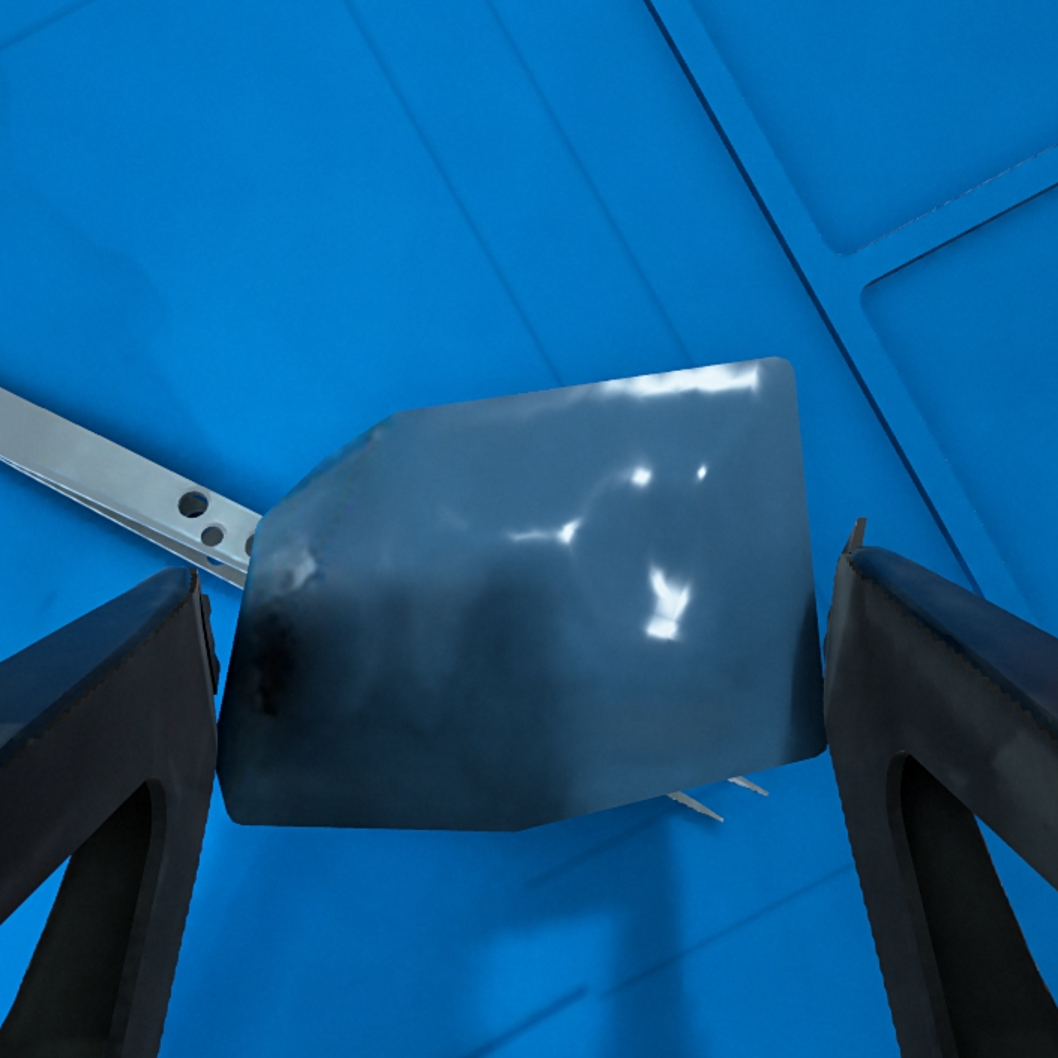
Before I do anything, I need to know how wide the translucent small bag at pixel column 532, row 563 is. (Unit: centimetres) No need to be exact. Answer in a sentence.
The translucent small bag at pixel column 532, row 563 is approximately 5 centimetres in width.
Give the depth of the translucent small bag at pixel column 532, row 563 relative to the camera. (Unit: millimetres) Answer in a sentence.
The estimated depth of the translucent small bag at pixel column 532, row 563 from the camera is 101 millimetres.
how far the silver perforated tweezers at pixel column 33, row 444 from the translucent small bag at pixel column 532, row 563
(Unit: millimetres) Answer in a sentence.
Measured point to point, the silver perforated tweezers at pixel column 33, row 444 and the translucent small bag at pixel column 532, row 563 are 97 millimetres apart.
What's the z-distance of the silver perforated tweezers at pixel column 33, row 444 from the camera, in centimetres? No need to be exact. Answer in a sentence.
Along the camera's viewing axis, the silver perforated tweezers at pixel column 33, row 444 is 17 centimetres out.
